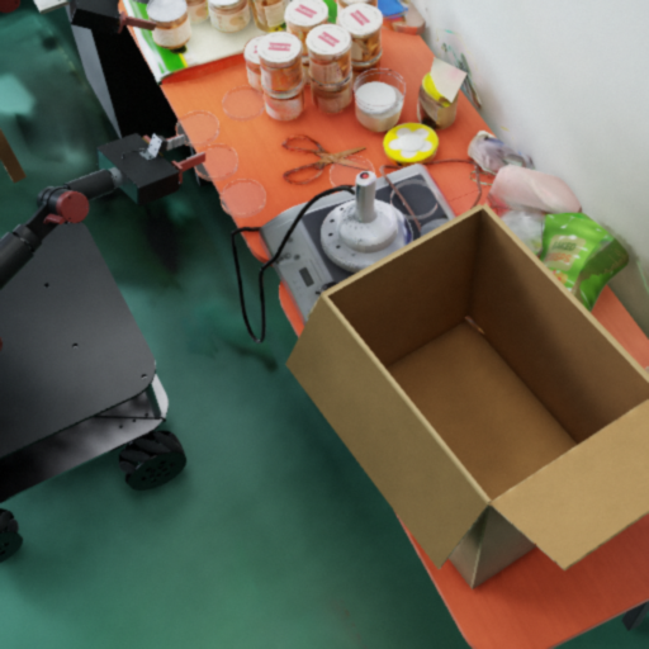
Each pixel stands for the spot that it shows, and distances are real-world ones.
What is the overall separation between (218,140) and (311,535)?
927mm

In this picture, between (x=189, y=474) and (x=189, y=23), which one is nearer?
(x=189, y=23)

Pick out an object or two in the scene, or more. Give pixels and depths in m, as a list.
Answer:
- brown cardboard box (498,478): 1.794 m
- clear lid (217,170): 2.179 m

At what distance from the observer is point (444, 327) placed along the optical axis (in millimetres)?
1929

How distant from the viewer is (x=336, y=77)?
7.090ft

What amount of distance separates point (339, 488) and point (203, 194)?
0.970 meters

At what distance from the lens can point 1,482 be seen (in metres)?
2.489

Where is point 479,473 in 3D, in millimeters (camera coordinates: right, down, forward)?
(252, 242, 1800)

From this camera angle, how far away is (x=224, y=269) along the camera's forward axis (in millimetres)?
2950

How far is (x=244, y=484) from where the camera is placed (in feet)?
8.568

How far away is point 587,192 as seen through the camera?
6.447 ft

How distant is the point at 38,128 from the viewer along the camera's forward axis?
10.662ft

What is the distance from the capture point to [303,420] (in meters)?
2.697

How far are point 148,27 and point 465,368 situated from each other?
0.980m

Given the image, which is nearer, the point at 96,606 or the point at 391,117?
the point at 391,117

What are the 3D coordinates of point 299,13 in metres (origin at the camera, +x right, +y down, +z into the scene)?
(-0.048, -0.609, 2.170)

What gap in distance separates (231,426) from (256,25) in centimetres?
95.0

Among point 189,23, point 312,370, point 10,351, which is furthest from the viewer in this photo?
point 10,351
